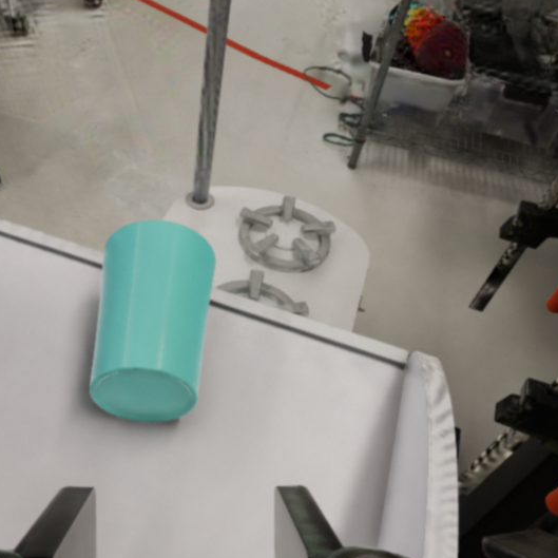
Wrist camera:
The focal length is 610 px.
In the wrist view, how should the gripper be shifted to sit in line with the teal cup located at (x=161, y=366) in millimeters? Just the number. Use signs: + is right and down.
[-9, -25]
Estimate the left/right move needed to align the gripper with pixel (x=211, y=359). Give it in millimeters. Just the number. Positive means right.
9
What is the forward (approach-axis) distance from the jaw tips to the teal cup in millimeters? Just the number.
83
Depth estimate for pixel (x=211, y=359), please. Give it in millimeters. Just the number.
264
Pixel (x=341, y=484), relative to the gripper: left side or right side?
right
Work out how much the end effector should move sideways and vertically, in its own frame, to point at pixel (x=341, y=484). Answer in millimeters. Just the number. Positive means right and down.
[57, 21]
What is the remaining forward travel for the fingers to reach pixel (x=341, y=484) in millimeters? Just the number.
101
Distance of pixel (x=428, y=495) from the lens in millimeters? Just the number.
175
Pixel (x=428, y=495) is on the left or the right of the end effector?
right
